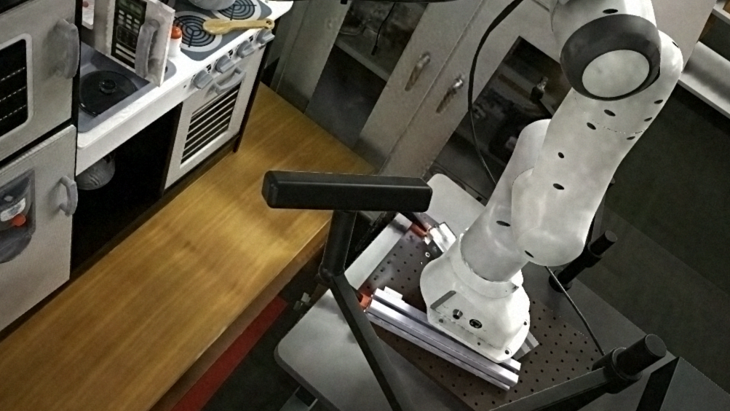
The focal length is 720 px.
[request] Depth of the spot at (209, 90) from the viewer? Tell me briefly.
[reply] 1.56 metres.
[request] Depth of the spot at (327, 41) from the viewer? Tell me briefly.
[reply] 2.06 metres.
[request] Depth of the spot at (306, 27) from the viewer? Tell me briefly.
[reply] 2.07 metres.
